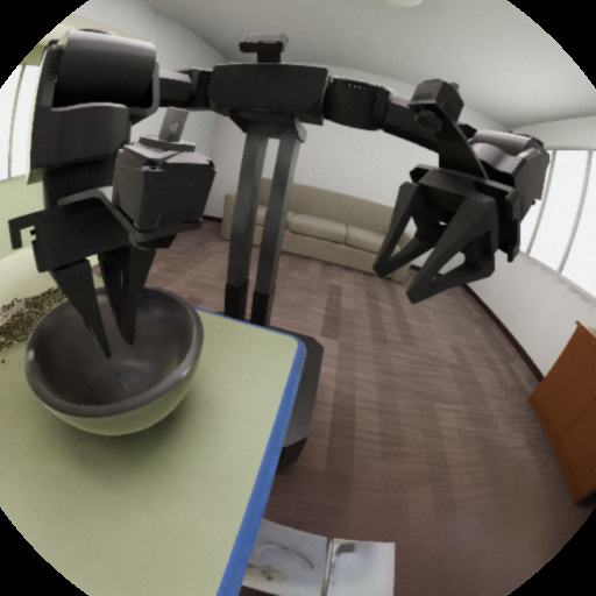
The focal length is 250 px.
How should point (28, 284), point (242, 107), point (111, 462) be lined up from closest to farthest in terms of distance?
point (111, 462) → point (28, 284) → point (242, 107)

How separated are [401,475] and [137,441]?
1.108m

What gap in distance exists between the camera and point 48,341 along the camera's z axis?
12.2 centimetres

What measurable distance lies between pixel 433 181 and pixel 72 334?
1.053 ft

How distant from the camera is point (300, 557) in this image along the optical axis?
43.3 centimetres

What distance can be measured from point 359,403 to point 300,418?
0.528 m

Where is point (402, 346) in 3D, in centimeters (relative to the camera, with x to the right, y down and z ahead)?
(76.4, 35.4, 171.1)

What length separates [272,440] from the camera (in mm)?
164

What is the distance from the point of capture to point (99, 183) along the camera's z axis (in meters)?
0.088

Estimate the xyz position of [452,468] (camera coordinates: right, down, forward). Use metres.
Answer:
(0.739, 0.817, 0.845)

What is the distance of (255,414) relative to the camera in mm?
181

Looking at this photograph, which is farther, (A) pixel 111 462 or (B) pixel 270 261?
(B) pixel 270 261

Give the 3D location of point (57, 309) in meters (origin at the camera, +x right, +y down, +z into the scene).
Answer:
(-0.195, 0.009, 0.137)

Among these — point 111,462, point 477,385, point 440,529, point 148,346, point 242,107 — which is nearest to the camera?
point 111,462

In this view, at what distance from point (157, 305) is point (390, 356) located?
1615mm

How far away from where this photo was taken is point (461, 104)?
10.2 centimetres

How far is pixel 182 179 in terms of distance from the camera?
0.194 ft

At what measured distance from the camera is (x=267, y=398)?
0.198 metres

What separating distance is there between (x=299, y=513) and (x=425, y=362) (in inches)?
51.99

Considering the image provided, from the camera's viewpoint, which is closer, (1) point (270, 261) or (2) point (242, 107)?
(2) point (242, 107)

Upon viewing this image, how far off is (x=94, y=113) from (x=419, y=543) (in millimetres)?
1241

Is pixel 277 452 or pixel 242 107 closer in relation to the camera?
pixel 277 452

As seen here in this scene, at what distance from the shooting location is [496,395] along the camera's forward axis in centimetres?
133.1
